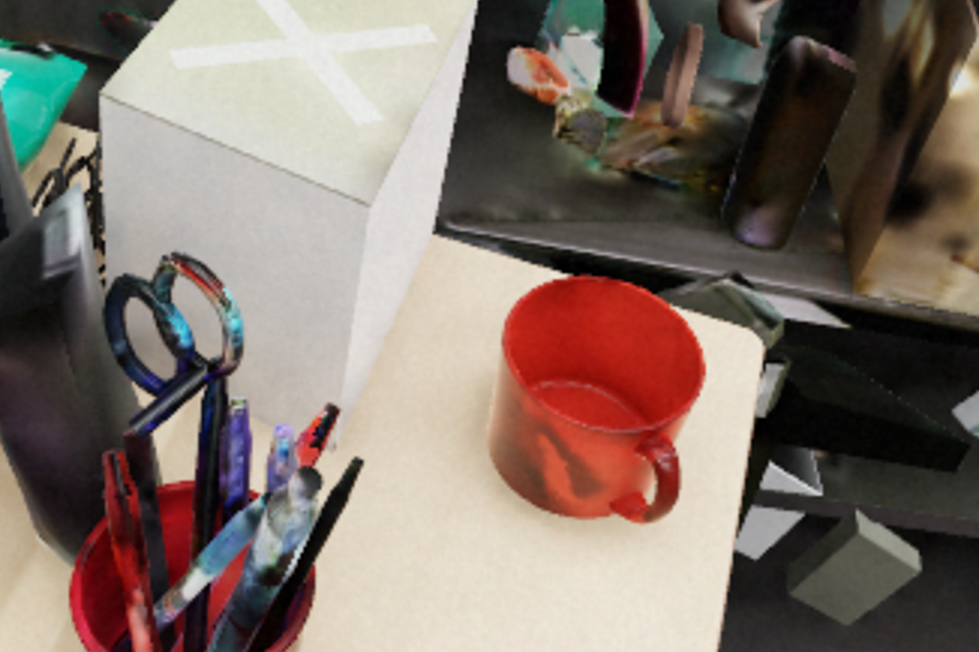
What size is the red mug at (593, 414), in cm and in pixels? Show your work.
Actual span ≈ 11.1 cm
Opposite edges: (576, 519), (616, 279)
Apparent span = √((616 - 576)² + (519 - 279)²) = 243 px
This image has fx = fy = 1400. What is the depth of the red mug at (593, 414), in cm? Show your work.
Depth = focal length × actual span / apparent span = 1400 × 11.1 / 243 = 64.0 cm
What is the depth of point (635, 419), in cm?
68.1
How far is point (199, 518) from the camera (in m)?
0.510
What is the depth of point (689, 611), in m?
0.621
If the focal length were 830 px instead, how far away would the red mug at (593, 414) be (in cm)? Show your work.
Depth = focal length × actual span / apparent span = 830 × 11.1 / 243 = 37.9 cm
